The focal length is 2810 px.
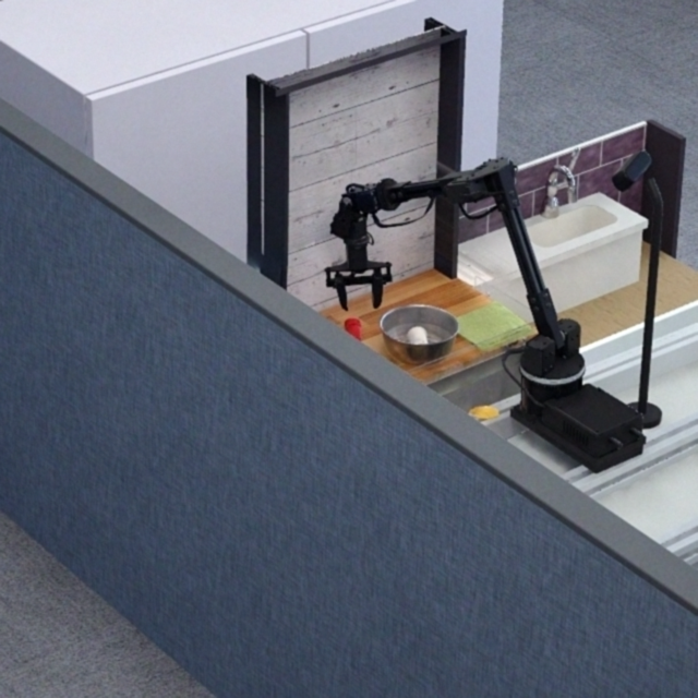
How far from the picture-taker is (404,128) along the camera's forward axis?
431.0cm

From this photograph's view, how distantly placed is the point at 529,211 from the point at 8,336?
88.4 cm

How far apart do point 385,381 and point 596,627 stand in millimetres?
471

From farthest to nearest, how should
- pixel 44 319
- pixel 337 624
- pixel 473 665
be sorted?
pixel 44 319, pixel 337 624, pixel 473 665

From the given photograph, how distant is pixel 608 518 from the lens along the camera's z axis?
138.38 inches

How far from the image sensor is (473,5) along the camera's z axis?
5101mm

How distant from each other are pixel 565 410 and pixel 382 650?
0.43 metres

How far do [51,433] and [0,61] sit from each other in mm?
684

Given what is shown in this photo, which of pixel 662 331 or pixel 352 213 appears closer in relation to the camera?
pixel 352 213

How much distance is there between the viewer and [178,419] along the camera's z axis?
425.8 cm

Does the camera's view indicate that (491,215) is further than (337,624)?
Yes

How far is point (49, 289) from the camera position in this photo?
14.658 ft

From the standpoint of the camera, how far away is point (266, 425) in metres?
4.05

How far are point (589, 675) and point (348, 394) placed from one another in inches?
21.06

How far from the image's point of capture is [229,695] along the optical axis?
4404 millimetres

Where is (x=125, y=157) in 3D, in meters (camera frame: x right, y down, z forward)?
(-0.376, -0.323, 4.741)

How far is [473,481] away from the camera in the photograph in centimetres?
366.4

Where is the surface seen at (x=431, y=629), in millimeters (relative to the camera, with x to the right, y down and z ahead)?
(113, 386, 3862)

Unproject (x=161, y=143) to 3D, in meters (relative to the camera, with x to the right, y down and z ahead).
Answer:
(-0.318, -0.349, 4.777)

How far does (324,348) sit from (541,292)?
0.36 metres

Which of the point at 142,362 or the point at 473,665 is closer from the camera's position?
the point at 473,665

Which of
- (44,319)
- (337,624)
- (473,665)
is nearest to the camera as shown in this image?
(473,665)

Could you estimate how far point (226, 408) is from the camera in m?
4.13
